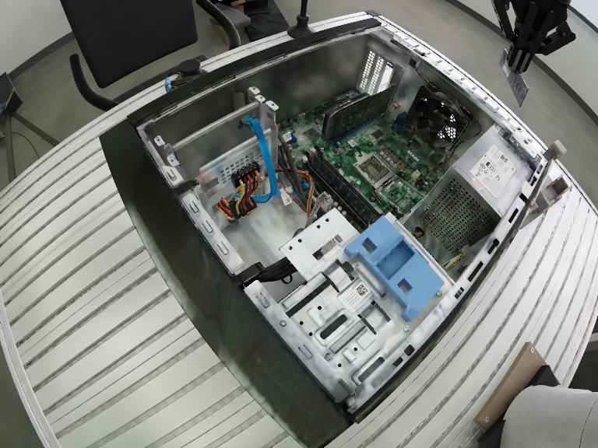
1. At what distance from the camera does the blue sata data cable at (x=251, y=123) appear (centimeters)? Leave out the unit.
24.1
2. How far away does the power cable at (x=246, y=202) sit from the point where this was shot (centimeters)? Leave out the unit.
26.1
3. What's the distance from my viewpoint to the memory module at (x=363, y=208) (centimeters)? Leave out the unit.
39.8
